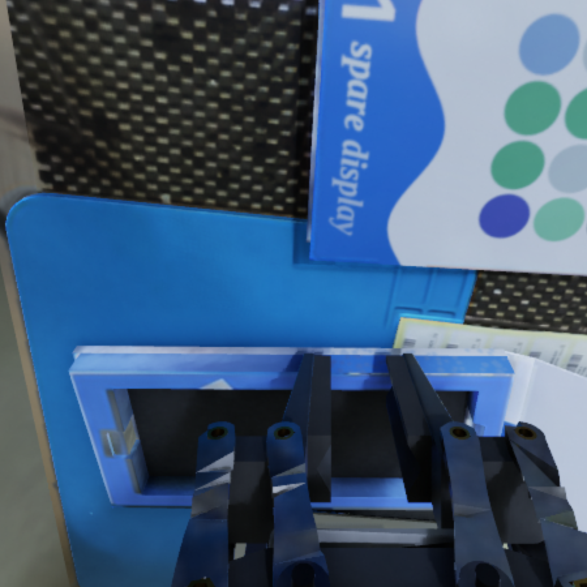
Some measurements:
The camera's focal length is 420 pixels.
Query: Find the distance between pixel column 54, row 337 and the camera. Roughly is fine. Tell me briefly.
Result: It's 23 centimetres away.
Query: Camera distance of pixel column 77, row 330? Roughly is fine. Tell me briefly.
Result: It's roughly 23 centimetres from the lens.
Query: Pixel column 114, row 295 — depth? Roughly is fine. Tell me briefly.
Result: Maybe 21 centimetres.
